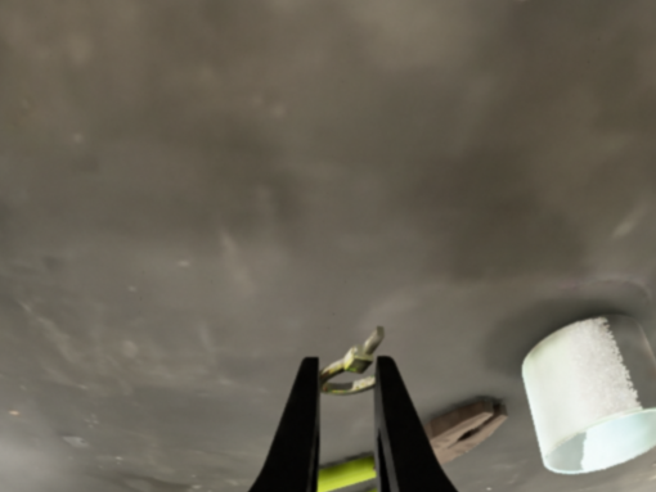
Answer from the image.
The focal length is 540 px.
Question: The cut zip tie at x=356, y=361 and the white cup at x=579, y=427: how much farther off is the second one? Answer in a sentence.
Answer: Compared with the cut zip tie at x=356, y=361, the white cup at x=579, y=427 is farther from the lens by 1.9 inches.

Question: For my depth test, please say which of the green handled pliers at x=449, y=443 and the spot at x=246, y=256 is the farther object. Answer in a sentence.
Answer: Of the green handled pliers at x=449, y=443 and the spot at x=246, y=256, the one with the larger depth is the green handled pliers at x=449, y=443.

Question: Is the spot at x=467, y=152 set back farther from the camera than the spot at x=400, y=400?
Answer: yes

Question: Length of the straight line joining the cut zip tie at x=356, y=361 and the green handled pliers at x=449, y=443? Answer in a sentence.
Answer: A string stretched from the cut zip tie at x=356, y=361 to the green handled pliers at x=449, y=443 would measure 5.6 inches.

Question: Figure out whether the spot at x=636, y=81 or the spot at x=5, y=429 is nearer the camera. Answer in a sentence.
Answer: The nearer to the camera, of the spot at x=5, y=429 and the spot at x=636, y=81, is the spot at x=636, y=81.

